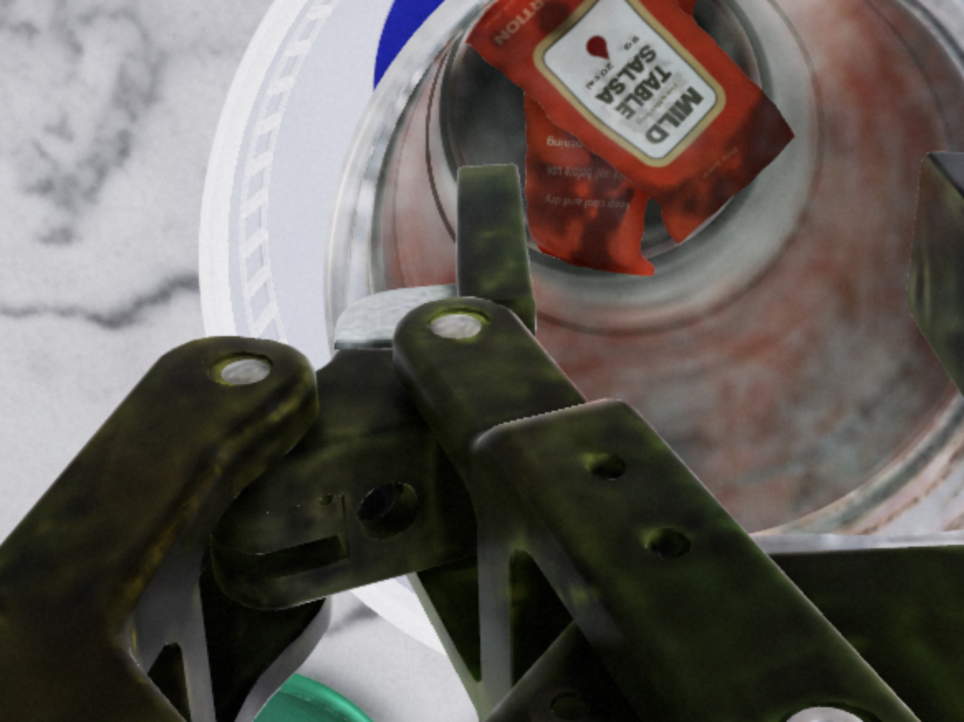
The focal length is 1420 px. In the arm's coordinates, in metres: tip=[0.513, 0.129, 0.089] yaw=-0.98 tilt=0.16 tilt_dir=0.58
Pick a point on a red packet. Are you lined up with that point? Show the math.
Red packet: at (588, 77)
Going straight down, the gripper lands at: (610, 88)
Gap right in the picture ≈ -0.004 m
Gap up in the picture ≈ 0.003 m
Picture right, in the arm's axes = (cos(yaw), sin(yaw)) = (cos(-0.98), sin(-0.98)) = (0.557, -0.830)
Picture up, in the arm's axes = (-sin(yaw), cos(yaw)) = (0.830, 0.557)
Move = gap right × picture right + gap up × picture up = -0.004 × (0.557, -0.830) + 0.003 × (0.830, 0.557) = (0.000, 0.005) m
Goal = tip + move = (0.513, 0.129) + (0.000, 0.005) = (0.513, 0.134) m
Length of the move = √(0.000² + 0.005²) = 0.005 m
Lined up (within 0.02 m)? 0.005 < 0.02, so yes
